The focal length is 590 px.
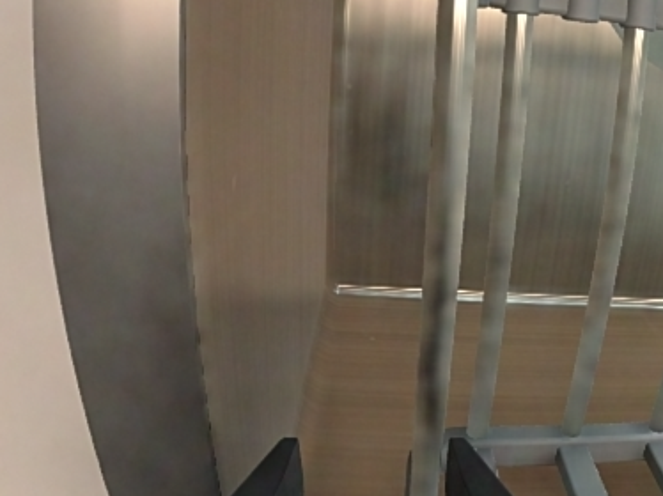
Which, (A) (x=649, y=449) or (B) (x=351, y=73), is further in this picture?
(B) (x=351, y=73)

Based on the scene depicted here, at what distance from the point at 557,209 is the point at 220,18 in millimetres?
241

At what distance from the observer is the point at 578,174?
280 mm

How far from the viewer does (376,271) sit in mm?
308

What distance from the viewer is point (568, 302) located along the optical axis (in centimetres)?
30.2

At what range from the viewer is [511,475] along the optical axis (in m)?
0.181

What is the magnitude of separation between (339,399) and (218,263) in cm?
14.0

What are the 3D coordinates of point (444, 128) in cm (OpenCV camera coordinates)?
(1.8, -1.9, 9.4)

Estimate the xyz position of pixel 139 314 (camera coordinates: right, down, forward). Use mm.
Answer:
(-29, 10, 86)

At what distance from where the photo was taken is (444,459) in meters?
0.159

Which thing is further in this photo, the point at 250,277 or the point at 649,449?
the point at 649,449

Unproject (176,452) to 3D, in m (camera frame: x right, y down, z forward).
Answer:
(-0.027, 0.035, 0.096)

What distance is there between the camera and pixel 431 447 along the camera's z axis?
11.6cm

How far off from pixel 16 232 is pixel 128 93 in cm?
3.1

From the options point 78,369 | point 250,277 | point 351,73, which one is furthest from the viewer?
point 351,73

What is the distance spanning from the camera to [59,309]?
9.0 centimetres

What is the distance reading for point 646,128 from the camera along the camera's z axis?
26.8cm

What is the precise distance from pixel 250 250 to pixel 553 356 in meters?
0.182

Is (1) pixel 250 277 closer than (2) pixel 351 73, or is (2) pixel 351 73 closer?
(1) pixel 250 277

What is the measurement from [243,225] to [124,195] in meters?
0.037

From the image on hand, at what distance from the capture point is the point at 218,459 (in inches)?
3.89

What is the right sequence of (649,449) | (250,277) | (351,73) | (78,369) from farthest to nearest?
(351,73), (649,449), (250,277), (78,369)

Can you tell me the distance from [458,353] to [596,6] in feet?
0.571
